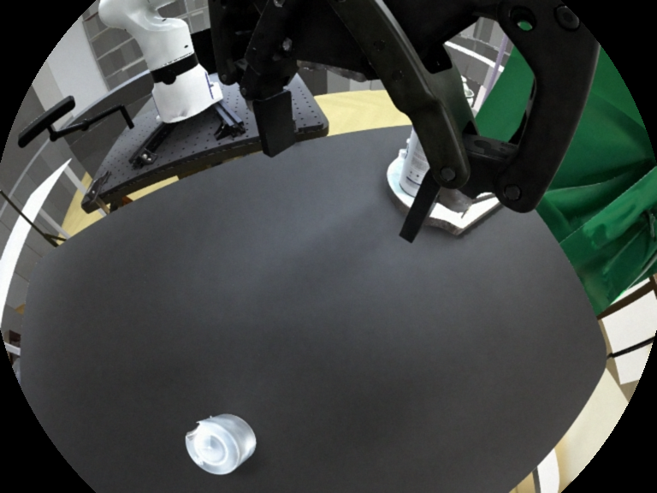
Is it the case that the spot at pixel (414,138) lies farther from the camera than the translucent whitish cylinder at pixel (217,441)? Write 1 for yes and 0 for no.

1

How far is the spot at pixel (289,155) from me, looking through this camera? In centimetres, please.

40.6 cm

does the spot at pixel (531,333) sit closer to the lens than the spot at pixel (316,114) does
Write 1 for yes and 0 for no.

1

Estimate how far the translucent whitish cylinder at pixel (217,441) lies from the spot at pixel (287,425) in the physical scene. In centimetres, please.

7.7 cm

How far is the spot at pixel (103,234) from me, looking through this camera? In centimetres, please.

32.2 cm

What's the camera's distance to the spot at pixel (287,425)? In centimetres, please.

19.2 cm

Where along the depth axis is the spot at pixel (562,254), counting from the camera? In centimetres, please.

29.1 cm

